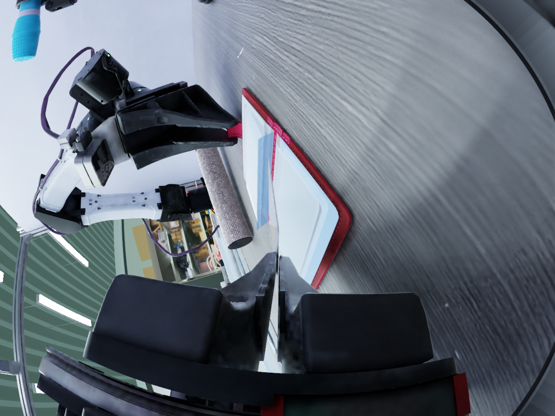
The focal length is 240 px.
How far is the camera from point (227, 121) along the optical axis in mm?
231

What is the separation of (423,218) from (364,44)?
0.210 feet

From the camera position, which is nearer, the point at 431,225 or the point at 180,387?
the point at 180,387

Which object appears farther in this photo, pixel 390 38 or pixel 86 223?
pixel 86 223

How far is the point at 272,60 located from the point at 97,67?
227mm

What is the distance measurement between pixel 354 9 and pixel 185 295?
10.2 cm

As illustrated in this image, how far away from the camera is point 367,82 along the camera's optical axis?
0.08 m

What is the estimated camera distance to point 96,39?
405mm

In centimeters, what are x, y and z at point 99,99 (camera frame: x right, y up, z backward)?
(-23.0, 14.0, -23.7)

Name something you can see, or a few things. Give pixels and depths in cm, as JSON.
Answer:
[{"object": "glittery cylinder", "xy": [234, 234], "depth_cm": 32.3}]

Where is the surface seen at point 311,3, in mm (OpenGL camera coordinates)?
(16, 95, -85)

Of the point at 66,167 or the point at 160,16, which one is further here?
the point at 160,16

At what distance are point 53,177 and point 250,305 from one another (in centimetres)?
45.3

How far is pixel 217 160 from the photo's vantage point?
1.228 feet

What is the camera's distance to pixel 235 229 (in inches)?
12.80

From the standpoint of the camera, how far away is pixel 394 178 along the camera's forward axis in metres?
0.08

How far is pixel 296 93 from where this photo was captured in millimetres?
125

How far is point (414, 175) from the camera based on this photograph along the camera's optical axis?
0.07 meters
